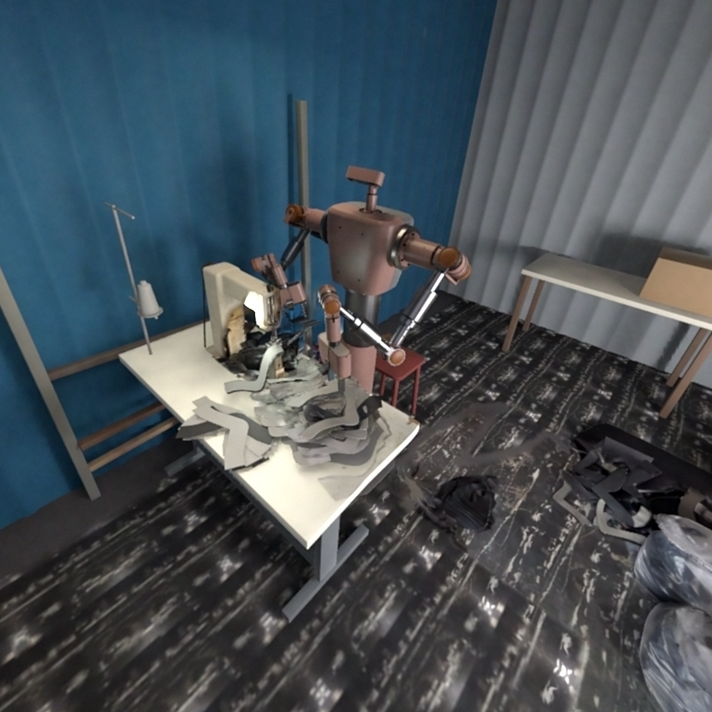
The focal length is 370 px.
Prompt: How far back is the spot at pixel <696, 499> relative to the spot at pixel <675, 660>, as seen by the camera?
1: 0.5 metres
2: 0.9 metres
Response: 1: 0.5 metres

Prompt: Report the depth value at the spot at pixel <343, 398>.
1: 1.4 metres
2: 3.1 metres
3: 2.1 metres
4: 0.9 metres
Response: 1: 1.4 metres

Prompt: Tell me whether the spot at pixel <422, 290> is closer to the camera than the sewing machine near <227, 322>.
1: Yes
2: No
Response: 1: Yes

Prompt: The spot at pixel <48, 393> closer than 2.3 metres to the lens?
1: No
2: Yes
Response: 2: Yes

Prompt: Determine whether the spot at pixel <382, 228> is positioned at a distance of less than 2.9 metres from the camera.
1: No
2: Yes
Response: 2: Yes

